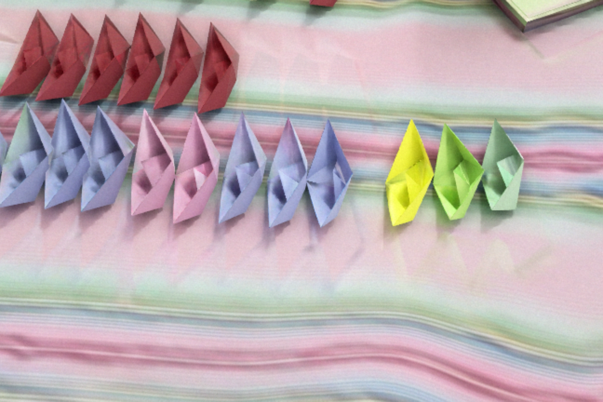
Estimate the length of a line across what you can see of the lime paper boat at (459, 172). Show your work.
True size ≈ 3.4 cm
Opposite edges: (435, 168), (480, 177)
Size in the image = √((480 - 435)² + (177 - 168)²) = 46 px
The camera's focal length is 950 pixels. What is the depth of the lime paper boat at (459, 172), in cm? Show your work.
Depth = focal length × true size / size in the image = 950 × 3.4 / 46 = 70.2 cm
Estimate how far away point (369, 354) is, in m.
0.60
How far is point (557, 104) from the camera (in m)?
0.70
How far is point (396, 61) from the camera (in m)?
0.72
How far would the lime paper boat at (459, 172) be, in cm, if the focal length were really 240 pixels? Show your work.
Depth = focal length × true size / size in the image = 240 × 3.4 / 46 = 17.7 cm
